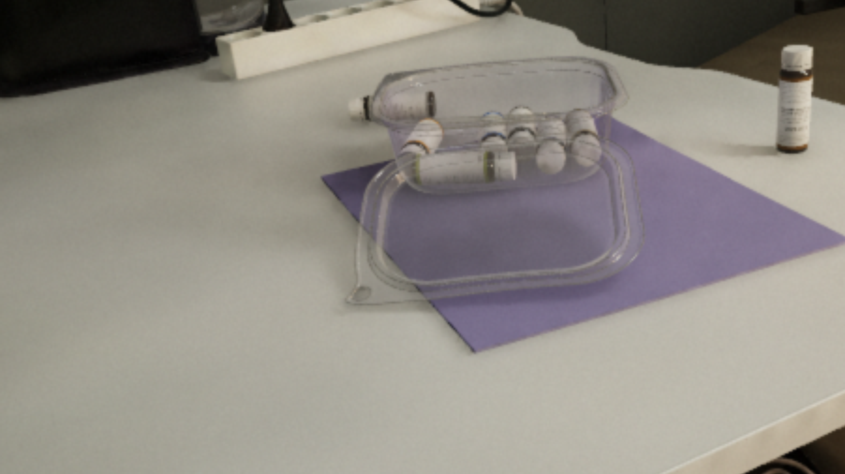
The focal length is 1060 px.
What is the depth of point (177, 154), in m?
0.952
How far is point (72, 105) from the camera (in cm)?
113.1
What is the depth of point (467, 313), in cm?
62.8
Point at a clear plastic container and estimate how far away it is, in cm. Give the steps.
Pixel: (459, 186)
Opposite edges: (365, 191), (633, 161)
Apparent size = √((633 - 365)² + (191 - 161)²) = 270 px
Actual size ≈ 18.2 cm
Depth = focal length × actual size / apparent size = 1060 × 18.2 / 270 = 71.5 cm
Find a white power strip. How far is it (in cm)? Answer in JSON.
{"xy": [411, 19], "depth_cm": 124.4}
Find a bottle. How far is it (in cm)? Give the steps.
Pixel: (791, 115)
Opposite edges: (791, 153), (796, 71)
Apparent size = √((796 - 791)² + (153 - 71)²) = 82 px
Actual size ≈ 6.2 cm
Depth = focal length × actual size / apparent size = 1060 × 6.2 / 82 = 80.1 cm
